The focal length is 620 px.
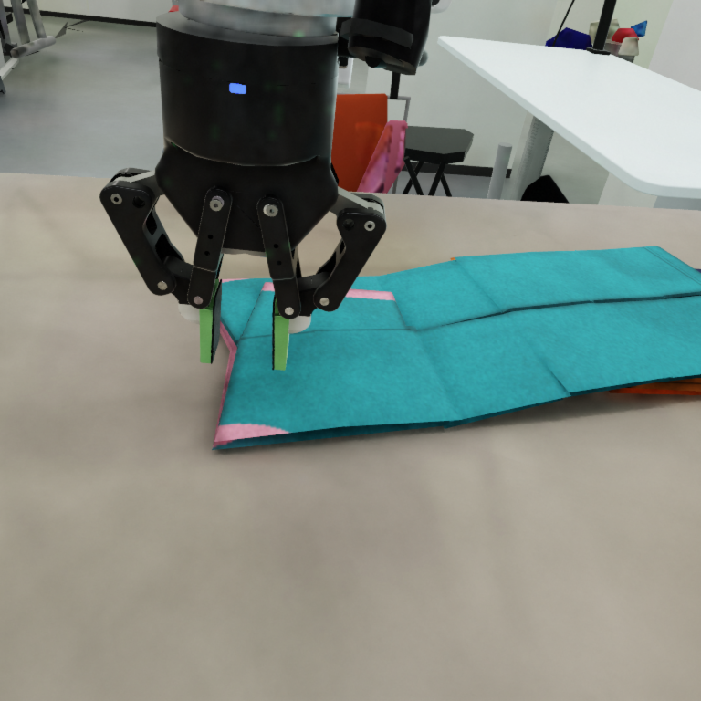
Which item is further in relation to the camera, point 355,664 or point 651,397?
point 651,397

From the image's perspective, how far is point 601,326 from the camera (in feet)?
1.43

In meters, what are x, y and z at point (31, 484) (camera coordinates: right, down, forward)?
(-0.156, 0.066, 0.303)

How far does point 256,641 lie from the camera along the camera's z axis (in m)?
0.25

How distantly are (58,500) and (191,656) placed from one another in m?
0.10

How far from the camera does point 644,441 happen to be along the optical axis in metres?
0.38

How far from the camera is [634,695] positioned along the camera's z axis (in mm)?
252

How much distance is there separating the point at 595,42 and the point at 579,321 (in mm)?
1813

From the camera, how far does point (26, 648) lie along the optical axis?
23.9 centimetres

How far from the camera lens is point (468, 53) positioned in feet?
5.34

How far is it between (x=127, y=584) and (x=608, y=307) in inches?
14.68

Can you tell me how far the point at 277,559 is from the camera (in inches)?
11.20

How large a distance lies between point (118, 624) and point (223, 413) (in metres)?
0.12

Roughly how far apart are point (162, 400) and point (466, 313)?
0.720 ft

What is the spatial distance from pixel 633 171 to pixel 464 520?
0.82 metres

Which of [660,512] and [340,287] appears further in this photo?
[660,512]

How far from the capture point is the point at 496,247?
1.932 feet

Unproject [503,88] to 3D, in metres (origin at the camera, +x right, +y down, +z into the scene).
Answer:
(0.339, -0.579, 1.366)

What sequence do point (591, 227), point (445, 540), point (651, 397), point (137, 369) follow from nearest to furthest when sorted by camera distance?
point (445, 540) → point (137, 369) → point (651, 397) → point (591, 227)

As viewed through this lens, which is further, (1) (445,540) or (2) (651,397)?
(2) (651,397)

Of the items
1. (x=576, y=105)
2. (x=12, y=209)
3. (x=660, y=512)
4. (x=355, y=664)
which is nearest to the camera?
(x=355, y=664)

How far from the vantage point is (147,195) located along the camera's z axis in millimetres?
284

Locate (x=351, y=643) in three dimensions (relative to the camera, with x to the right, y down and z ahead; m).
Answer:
(0.001, 0.122, 0.256)
